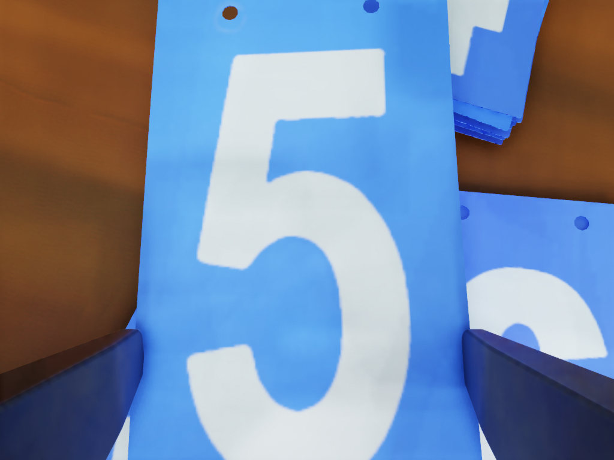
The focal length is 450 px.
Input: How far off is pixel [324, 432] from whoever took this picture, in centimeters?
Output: The camera is 9.9 cm from pixel [324, 432].
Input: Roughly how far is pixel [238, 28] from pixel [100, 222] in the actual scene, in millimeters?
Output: About 84 mm.
